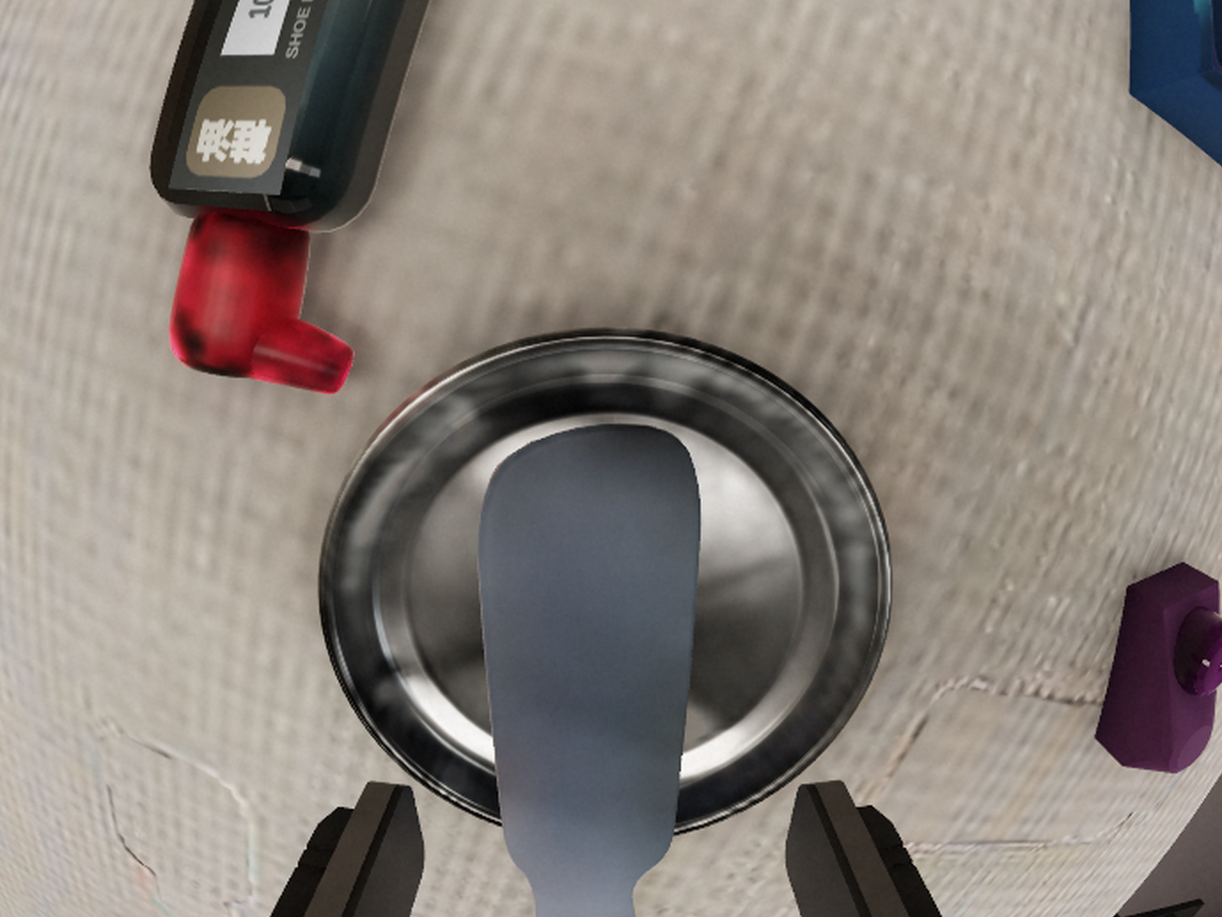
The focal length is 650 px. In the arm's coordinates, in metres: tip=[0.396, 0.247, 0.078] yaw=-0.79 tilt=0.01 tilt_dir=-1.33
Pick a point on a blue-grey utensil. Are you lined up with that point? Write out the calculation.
Blue-grey utensil: at (589, 747)
Spot straight below the gripper: (604, 761)
Error right in the image: about -0.003 m
Error up in the image: about 0.004 m
Image right, in the arm's axes = (cos(yaw), sin(yaw)) = (cos(-0.79), sin(-0.79)) = (0.704, -0.710)
Image up, in the arm's axes = (-sin(yaw), cos(yaw)) = (0.710, 0.704)
Move = error right * image right + error up * image up = -0.003 * (0.704, -0.710) + 0.004 * (0.710, 0.704) = (0.001, 0.005) m
New position = tip + move = (0.396, 0.247) + (0.001, 0.005) = (0.397, 0.252) m
Length of the move = sqrt(0.001^2 + 0.005^2) = 0.005 m
Lined up (within 0.02 m)? 0.005 < 0.02, so yes
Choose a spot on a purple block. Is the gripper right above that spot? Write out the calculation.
Purple block: at (1159, 614)
Spot straight below the gripper: (604, 761)
Error right in the image: about 0.175 m
Error up in the image: about 0.002 m
Image right, in the arm's axes = (cos(yaw), sin(yaw)) = (cos(-0.79), sin(-0.79)) = (0.704, -0.710)
Image up, in the arm's axes = (-sin(yaw), cos(yaw)) = (0.710, 0.704)
Move = error right * image right + error up * image up = 0.175 * (0.704, -0.710) + 0.002 * (0.710, 0.704) = (0.125, -0.123) m
New position = tip + move = (0.396, 0.247) + (0.125, -0.123) = (0.521, 0.124) m
Length of the move = sqrt(0.125^2 + (-0.123)^2) = 0.175 m
Lined up (within 0.02 m)? 0.175 >= 0.02, so no
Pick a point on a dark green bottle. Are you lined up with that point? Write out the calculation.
Dark green bottle: at (272, 73)
Spot straight below the gripper: (604, 761)
Error right in the image: about -0.066 m
Error up in the image: about 0.135 m
Image right, in the arm's axes = (cos(yaw), sin(yaw)) = (cos(-0.79), sin(-0.79)) = (0.704, -0.710)
Image up, in the arm's axes = (-sin(yaw), cos(yaw)) = (0.710, 0.704)
Move = error right * image right + error up * image up = -0.066 * (0.704, -0.710) + 0.135 * (0.710, 0.704) = (0.049, 0.142) m
New position = tip + move = (0.396, 0.247) + (0.049, 0.142) = (0.445, 0.389) m
Length of the move = sqrt(0.049^2 + 0.142^2) = 0.150 m
Lined up (within 0.02 m)? 0.150 >= 0.02, so no
